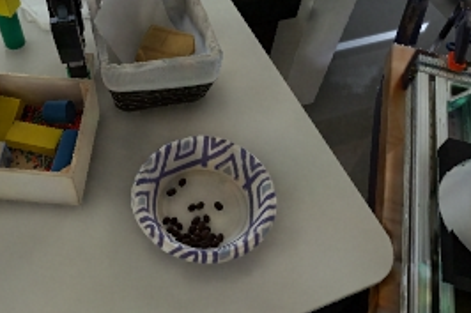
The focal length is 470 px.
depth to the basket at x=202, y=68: 53.4 centimetres.
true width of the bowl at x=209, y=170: 15.1 centimetres.
